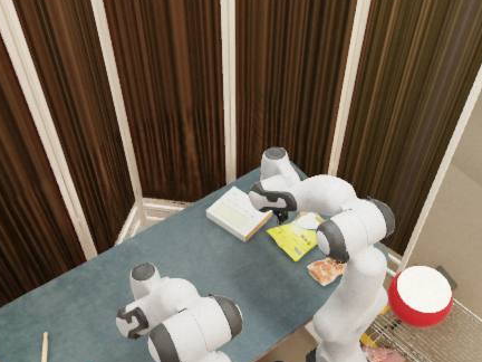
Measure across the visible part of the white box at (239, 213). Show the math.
True size ≈ 21.5 cm
Edges: (218, 200), (260, 227)
Size in pixels = √((260 - 218)² + (227 - 200)²) = 50 px
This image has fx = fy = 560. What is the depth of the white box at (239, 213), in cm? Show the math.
Depth = focal length · true size / size in pixels = 560 · 21.5 / 50 = 240.8 cm
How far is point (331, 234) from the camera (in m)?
1.40
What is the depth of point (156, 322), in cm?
139.4
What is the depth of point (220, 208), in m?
2.29
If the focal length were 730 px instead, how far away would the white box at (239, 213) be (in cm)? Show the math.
Depth = focal length · true size / size in pixels = 730 · 21.5 / 50 = 313.9 cm
